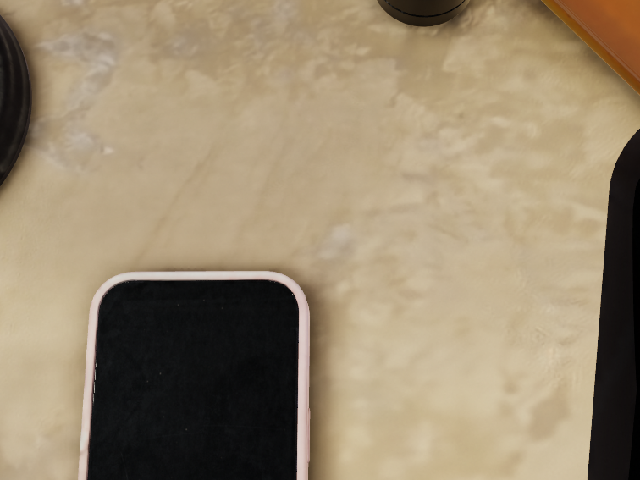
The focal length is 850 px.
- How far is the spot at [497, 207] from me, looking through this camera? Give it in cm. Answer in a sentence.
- The spot at [497, 207] is at a depth of 31.3cm.
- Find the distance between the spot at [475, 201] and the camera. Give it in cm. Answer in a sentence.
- The depth of the spot at [475, 201] is 31.4cm.
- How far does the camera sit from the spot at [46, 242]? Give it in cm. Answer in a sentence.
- The spot at [46, 242] lies at roughly 31.7cm from the camera.
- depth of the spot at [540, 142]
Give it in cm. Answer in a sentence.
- The spot at [540, 142] is at a depth of 31.9cm.
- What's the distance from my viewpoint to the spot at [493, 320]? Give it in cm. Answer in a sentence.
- Along the camera's viewing axis, the spot at [493, 320] is 30.1cm out.
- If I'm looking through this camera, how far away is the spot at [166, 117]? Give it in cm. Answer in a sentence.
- In camera coordinates, the spot at [166, 117] has a depth of 32.9cm.
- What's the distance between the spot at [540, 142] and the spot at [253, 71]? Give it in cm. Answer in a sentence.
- The straight-line distance between the spot at [540, 142] and the spot at [253, 71] is 11.4cm.
